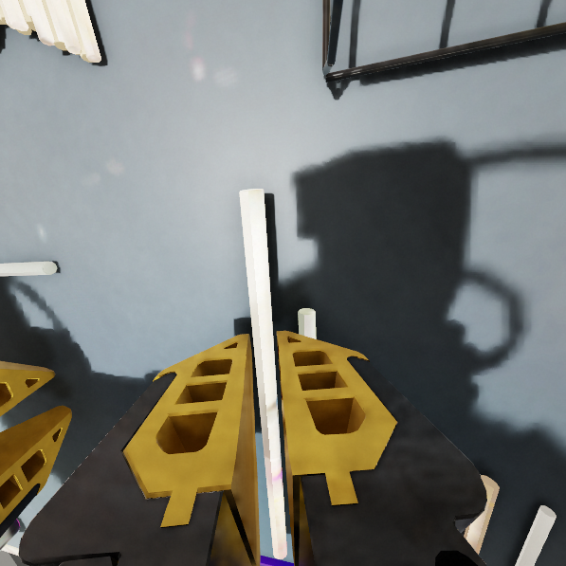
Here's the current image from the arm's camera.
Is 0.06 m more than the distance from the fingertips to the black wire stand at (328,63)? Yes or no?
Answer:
no
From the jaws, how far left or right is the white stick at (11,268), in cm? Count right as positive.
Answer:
-12.7
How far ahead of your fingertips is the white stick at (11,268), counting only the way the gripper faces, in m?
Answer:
0.038
